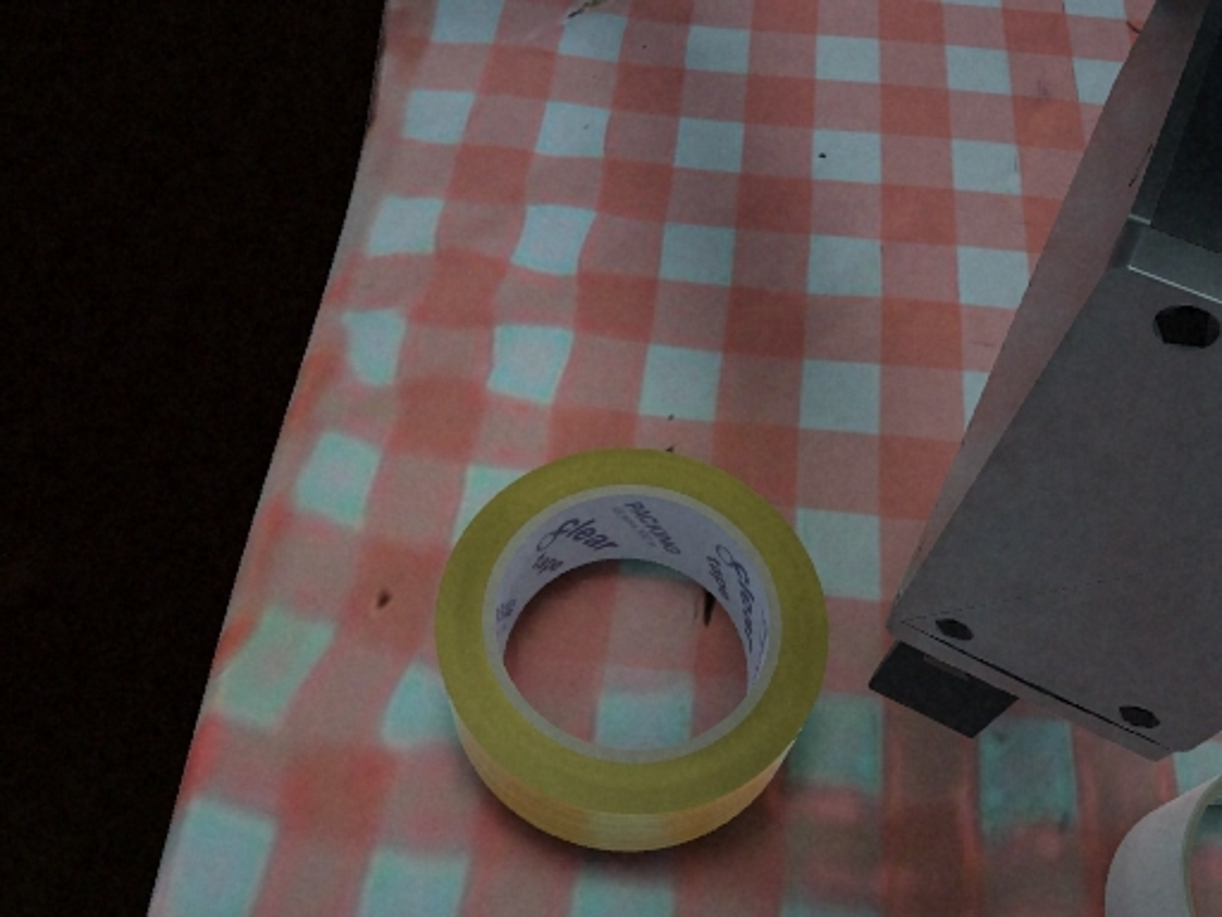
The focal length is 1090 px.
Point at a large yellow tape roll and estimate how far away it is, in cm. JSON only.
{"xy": [655, 796], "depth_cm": 27.7}
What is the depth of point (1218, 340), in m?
0.097
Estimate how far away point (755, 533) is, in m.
0.318
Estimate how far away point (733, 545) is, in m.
0.319
